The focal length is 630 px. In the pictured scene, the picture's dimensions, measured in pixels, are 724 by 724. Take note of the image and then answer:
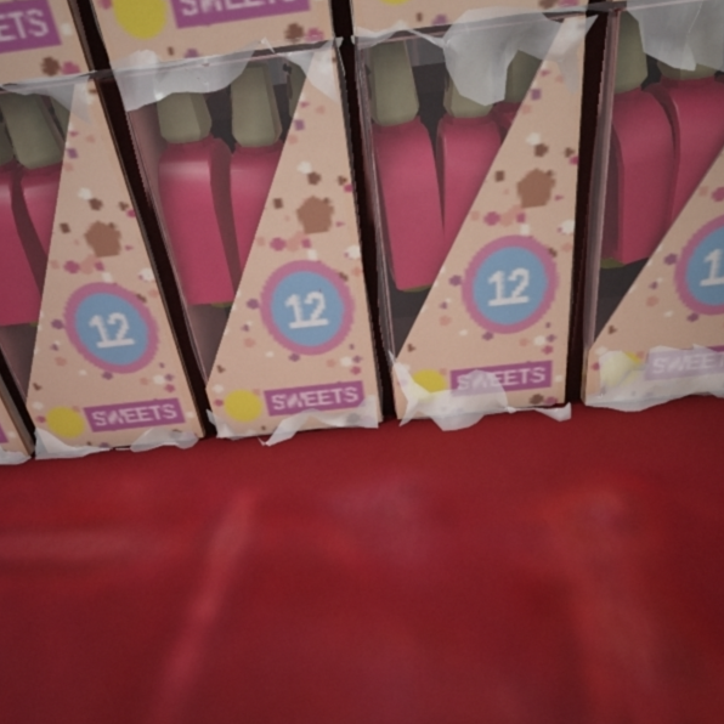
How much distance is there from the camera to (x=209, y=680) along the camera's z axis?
238mm

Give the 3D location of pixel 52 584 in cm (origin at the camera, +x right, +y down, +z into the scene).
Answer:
(-13.9, 10.0, 28.4)

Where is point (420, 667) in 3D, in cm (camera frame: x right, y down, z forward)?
(2.1, 11.1, 23.3)

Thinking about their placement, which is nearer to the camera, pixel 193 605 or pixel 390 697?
pixel 390 697

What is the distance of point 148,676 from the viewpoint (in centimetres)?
24.2

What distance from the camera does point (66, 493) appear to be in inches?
13.19

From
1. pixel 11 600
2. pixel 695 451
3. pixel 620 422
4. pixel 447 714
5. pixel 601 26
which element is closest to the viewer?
pixel 447 714

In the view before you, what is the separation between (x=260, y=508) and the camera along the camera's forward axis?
310 millimetres

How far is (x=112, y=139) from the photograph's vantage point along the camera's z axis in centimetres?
27.0

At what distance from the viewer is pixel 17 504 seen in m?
0.332

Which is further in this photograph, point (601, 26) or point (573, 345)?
point (573, 345)

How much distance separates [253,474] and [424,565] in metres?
0.107

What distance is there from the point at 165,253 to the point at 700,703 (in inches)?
10.97

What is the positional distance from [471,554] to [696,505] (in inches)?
4.03

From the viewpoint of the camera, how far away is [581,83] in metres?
0.259

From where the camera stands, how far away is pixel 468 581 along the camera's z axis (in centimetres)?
26.1

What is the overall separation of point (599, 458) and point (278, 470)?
0.532ft

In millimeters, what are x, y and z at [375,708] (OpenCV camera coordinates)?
(5, 120, 222)

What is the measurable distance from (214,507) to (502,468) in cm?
14.4

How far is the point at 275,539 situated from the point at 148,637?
65mm

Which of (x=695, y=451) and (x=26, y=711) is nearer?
(x=26, y=711)

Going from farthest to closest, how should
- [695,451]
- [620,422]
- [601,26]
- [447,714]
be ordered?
[620,422] → [695,451] → [601,26] → [447,714]

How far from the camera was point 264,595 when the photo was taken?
10.50 inches
